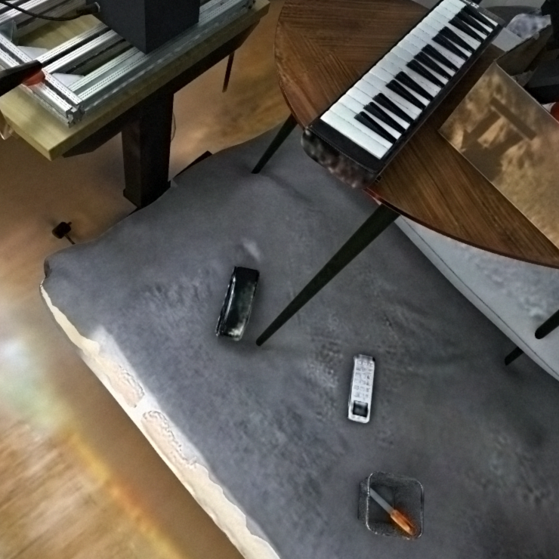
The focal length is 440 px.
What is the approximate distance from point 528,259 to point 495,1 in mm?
2091

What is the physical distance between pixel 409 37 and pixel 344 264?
324mm

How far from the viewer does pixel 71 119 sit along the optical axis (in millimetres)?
719

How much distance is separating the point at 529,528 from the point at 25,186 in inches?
66.40

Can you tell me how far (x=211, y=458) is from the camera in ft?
2.739

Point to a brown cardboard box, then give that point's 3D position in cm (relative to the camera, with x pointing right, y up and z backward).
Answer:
(504, 142), at (26.8, 16.3, -55.9)

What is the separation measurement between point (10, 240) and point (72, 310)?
2.130 feet

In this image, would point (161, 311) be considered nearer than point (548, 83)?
No

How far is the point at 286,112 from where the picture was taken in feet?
6.415

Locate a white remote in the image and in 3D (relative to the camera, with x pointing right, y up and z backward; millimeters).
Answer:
(362, 383), at (174, -220, -941)

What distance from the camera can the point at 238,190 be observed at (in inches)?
42.28

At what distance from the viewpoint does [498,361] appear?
1074mm

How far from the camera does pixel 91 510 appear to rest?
111.2cm

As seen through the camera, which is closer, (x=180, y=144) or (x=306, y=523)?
(x=306, y=523)

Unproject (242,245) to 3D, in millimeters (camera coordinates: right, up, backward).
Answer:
(-85, 77, -1008)

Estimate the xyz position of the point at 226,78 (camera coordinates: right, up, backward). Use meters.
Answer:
(-0.150, 0.554, -1.247)

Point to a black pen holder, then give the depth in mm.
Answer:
(387, 492), 873 mm

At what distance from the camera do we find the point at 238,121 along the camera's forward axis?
185.9 cm

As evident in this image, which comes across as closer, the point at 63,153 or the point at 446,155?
the point at 446,155

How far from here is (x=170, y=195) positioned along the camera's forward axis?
107.7cm
